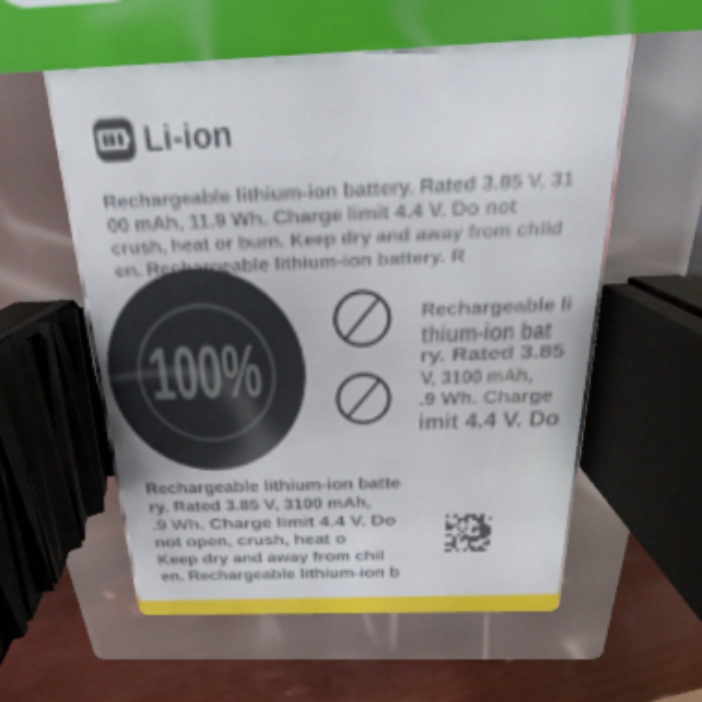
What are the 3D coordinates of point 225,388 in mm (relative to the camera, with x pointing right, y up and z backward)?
(-17, -5, -76)

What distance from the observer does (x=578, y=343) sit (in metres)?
0.077

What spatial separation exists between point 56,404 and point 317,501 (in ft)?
0.126

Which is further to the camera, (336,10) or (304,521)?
(304,521)

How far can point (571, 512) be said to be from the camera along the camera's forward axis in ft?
0.285

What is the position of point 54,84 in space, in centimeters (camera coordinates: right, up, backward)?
(-3.4, 3.0, -6.2)

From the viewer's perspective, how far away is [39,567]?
6.0 cm

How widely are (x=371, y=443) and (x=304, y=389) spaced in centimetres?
1.2

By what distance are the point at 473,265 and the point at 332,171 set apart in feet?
0.068

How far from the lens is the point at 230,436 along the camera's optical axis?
0.079m

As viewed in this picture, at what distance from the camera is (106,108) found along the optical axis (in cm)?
6.3

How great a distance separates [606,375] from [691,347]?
0.058ft

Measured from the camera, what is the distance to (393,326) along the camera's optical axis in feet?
0.245

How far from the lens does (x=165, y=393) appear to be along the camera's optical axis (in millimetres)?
76

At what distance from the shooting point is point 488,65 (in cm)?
6.5

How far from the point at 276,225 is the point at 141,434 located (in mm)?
35

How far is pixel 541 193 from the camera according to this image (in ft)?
0.229

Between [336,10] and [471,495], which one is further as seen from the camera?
[471,495]

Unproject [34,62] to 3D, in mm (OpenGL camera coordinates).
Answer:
(-36, 32, -61)
